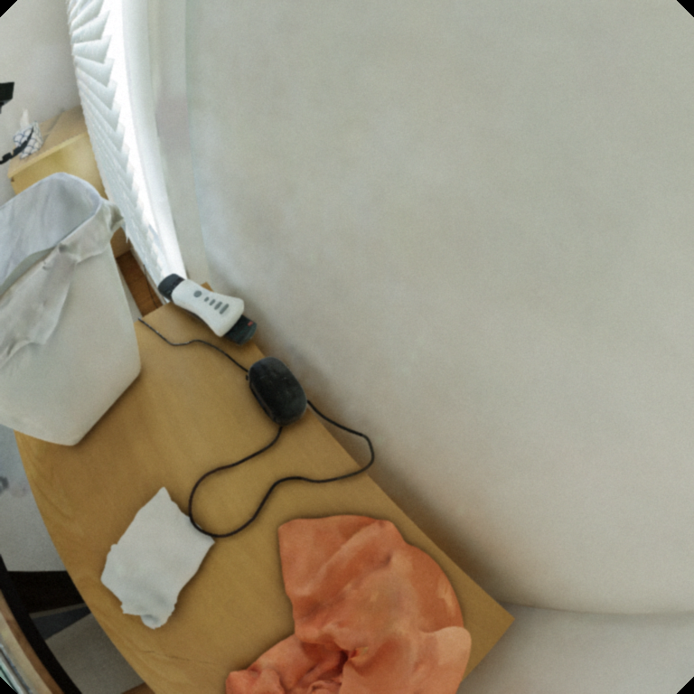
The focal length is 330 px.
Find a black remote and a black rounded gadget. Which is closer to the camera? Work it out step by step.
Black remote: at (241, 329), depth ≈ 51.2 cm
Black rounded gadget: at (284, 401), depth ≈ 44.4 cm
Comparison: 44.4 < 51.2
Answer: black rounded gadget
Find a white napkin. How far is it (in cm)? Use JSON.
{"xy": [141, 552], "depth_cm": 30.0}
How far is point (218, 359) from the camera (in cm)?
50.3
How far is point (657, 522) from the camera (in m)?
0.160
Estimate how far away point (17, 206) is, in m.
0.236
